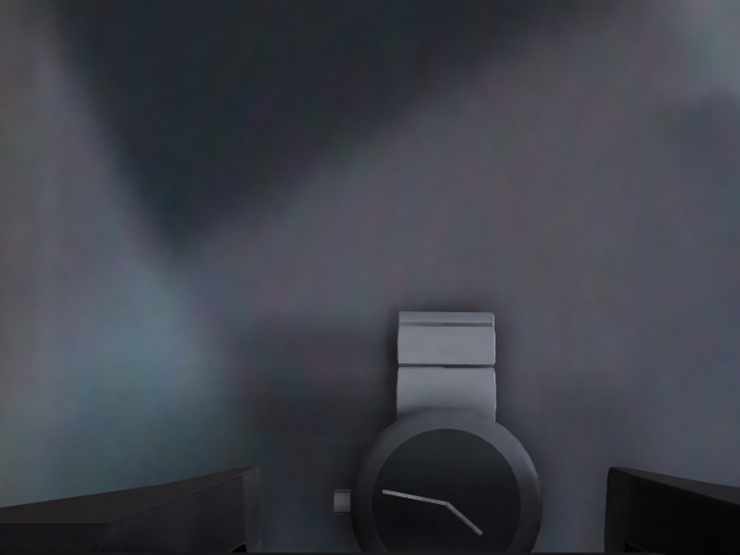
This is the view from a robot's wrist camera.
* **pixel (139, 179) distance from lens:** 8.2 inches
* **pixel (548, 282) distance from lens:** 7.9 inches
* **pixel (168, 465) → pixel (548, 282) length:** 3.0 inches
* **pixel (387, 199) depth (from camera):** 8.1 inches
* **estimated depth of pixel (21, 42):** 8.4 inches
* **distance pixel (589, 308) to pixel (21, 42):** 4.7 inches
